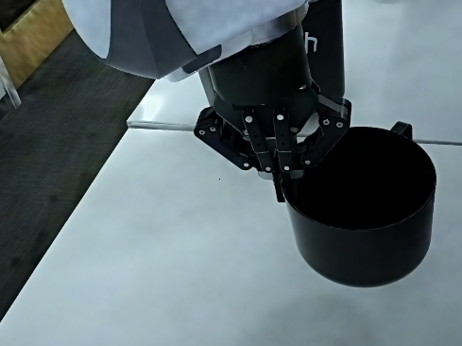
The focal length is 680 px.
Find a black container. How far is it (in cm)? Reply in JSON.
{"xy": [380, 204], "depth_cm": 64.9}
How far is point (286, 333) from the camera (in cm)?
63.1
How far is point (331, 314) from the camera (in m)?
0.636
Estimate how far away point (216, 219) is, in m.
0.771
